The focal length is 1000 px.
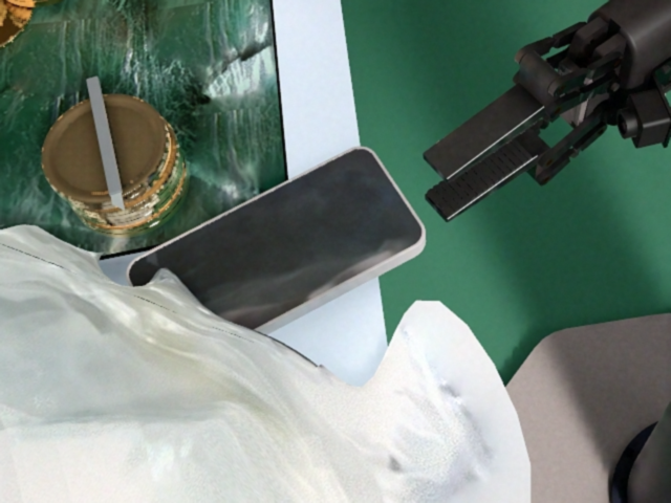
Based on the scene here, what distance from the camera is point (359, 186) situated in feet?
1.901

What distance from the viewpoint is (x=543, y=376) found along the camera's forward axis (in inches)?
50.93

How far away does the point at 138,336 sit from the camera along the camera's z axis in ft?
1.670

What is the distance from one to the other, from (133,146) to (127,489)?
0.208 metres

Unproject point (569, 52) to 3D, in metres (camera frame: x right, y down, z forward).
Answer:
(0.131, -0.111, 0.562)

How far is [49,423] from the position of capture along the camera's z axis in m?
0.467

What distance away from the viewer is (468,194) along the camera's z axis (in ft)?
1.895

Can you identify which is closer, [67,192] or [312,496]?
[312,496]

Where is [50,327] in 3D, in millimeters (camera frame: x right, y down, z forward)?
(-142, 38, 503)

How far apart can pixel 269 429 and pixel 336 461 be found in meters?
0.037

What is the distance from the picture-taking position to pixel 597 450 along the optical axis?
1244 millimetres

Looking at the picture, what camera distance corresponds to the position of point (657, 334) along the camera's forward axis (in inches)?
51.28

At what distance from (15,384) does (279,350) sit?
0.133 m

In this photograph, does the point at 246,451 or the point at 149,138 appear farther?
the point at 149,138

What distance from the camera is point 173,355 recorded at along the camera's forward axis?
504 mm

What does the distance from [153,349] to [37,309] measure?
0.206 feet

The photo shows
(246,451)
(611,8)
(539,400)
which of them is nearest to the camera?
(246,451)

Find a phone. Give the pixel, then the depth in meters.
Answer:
[365, 222], 0.568 meters
